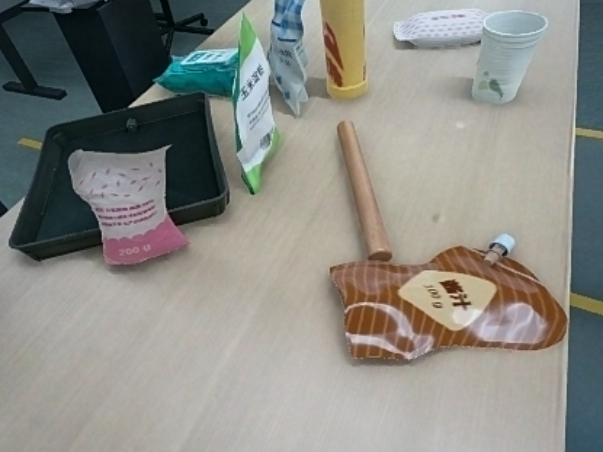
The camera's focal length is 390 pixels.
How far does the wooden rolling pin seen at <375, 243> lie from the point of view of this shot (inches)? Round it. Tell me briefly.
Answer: Somewhere near 17 inches.
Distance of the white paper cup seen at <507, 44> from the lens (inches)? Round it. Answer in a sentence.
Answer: It's about 21 inches away.
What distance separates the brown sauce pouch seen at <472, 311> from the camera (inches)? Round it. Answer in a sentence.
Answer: The depth is 15 inches.
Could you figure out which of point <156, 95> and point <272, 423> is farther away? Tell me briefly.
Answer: Farther: point <156, 95>
